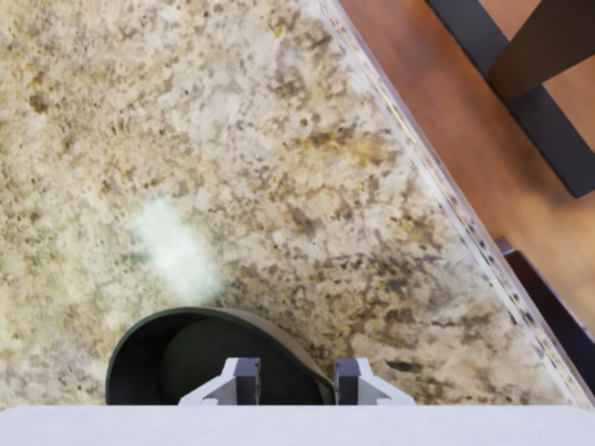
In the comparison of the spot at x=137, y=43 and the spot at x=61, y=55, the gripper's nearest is the spot at x=137, y=43.
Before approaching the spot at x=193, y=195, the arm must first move 6.3 cm to the left and 7.5 cm up.
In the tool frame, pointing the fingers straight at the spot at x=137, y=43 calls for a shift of 9.4 cm to the left and 16.4 cm up.
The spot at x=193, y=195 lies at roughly 23.1 cm from the camera.
